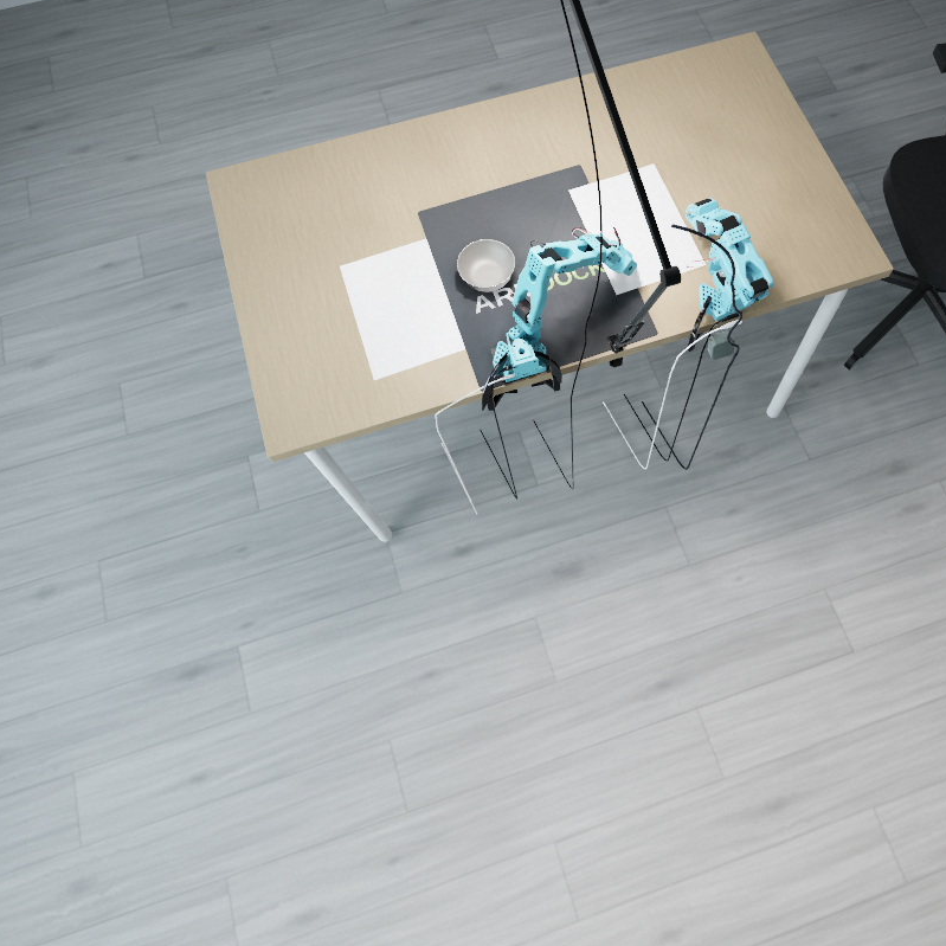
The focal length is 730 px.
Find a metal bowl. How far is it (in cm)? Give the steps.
Position in the image: (486, 256)
Endpoints: (461, 252), (510, 276)
Size in pixels = sqrt((510 - 461)^2 + (276 - 252)^2) = 55 px
True size ≈ 11.4 cm
Distance = focal length * true size / size in pixels = 730 * 11.4 / 55 = 151.3 cm
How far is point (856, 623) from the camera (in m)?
2.061
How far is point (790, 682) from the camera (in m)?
2.006
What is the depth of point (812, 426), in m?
2.265
